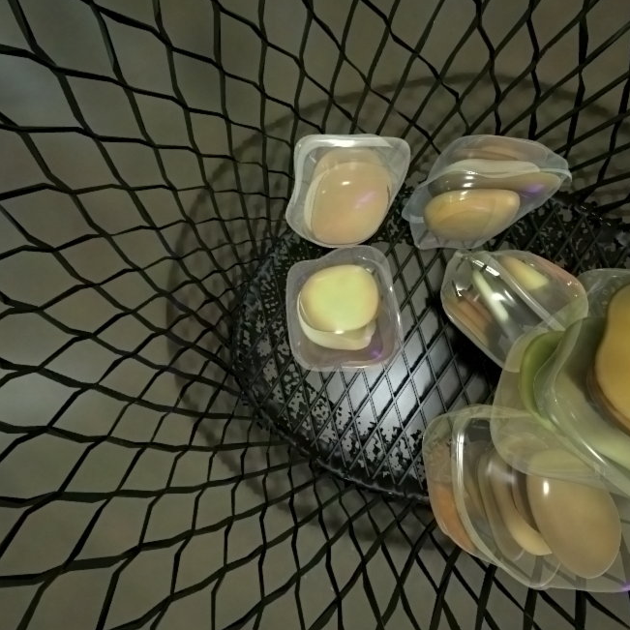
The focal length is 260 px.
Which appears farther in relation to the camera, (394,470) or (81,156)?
(81,156)

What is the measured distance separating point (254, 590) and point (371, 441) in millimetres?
74

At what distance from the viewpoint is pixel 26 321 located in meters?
0.144

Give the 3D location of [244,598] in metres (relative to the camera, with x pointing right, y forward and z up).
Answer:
(-0.027, 0.108, -0.111)

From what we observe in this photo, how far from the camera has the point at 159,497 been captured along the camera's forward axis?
0.214ft

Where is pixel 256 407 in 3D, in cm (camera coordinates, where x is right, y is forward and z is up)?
(-2.3, 11.0, -3.8)

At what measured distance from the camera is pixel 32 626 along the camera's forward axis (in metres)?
0.126

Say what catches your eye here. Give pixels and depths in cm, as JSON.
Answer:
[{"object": "black basket", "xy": [350, 472], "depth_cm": 10.0}, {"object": "clear plastic food container", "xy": [345, 298], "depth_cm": 7.7}]

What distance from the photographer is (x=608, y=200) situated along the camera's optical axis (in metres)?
0.093

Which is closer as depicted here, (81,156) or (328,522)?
(328,522)

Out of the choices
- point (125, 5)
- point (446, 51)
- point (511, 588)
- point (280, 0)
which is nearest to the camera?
point (511, 588)

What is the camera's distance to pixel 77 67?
0.510ft

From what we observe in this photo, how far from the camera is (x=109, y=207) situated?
0.141 m

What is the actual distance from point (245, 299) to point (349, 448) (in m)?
0.074

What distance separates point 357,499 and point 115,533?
0.353 feet

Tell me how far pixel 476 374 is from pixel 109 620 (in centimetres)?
18.2

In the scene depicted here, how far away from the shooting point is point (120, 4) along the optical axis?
15.4 centimetres

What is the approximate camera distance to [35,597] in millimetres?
45
